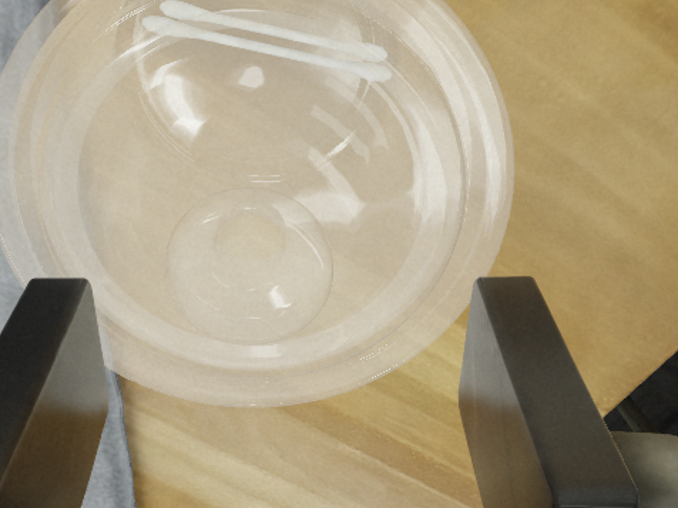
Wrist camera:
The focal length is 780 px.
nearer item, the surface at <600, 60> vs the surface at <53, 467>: The surface at <53, 467>
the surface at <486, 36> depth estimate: 0.228 metres
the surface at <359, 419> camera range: 0.295 metres
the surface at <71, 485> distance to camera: 0.085 metres
